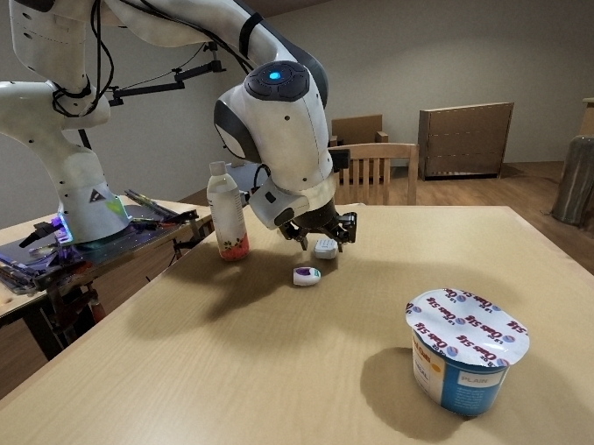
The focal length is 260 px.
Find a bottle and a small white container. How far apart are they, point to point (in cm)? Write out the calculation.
Bottle: pixel (224, 204), depth ≈ 51.1 cm
Small white container: pixel (305, 273), depth ≈ 45.1 cm
Difference in the image plane ≈ 19.7 cm
Depth difference = 51.1 − 45.1 = 6.0 cm
Total distance = √(difference in the image plane² + depth difference²) = √(19.7² + 6.0²) = 20.6 cm
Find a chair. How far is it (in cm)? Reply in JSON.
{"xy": [399, 149], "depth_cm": 112.0}
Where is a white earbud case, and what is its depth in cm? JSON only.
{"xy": [321, 249], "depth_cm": 52.2}
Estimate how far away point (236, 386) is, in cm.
29.7
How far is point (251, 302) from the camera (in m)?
0.428
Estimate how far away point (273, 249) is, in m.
0.588
